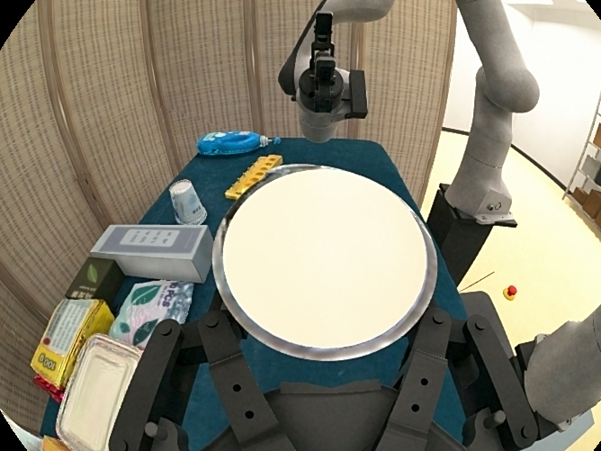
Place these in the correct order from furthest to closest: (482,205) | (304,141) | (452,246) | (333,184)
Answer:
(304,141) > (452,246) > (482,205) > (333,184)

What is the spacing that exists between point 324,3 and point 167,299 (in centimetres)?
62.3

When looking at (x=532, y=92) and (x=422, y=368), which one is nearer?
(x=422, y=368)

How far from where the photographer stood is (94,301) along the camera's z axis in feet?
0.914

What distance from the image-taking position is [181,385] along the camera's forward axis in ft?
0.251

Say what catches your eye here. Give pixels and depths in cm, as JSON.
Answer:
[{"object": "white cup", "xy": [176, 193], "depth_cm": 45.9}, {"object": "blue pump bottle", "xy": [225, 143], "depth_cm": 75.4}, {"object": "yellow package", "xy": [68, 331], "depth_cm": 22.8}, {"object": "white box", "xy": [172, 249], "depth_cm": 36.8}]

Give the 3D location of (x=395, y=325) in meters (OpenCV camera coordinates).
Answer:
(0.032, 0.034, 0.075)

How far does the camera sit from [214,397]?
0.248 m

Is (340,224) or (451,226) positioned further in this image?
(451,226)

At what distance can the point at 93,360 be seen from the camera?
0.213 metres

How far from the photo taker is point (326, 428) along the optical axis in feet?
0.170

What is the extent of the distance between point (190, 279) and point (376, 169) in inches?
23.19

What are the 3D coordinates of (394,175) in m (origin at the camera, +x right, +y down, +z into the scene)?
(0.278, -0.151, 0.686)

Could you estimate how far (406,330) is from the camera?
2.88 inches

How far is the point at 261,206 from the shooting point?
106mm

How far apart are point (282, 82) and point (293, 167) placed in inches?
18.20

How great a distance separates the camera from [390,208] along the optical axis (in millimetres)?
103

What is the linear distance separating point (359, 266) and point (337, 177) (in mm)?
47
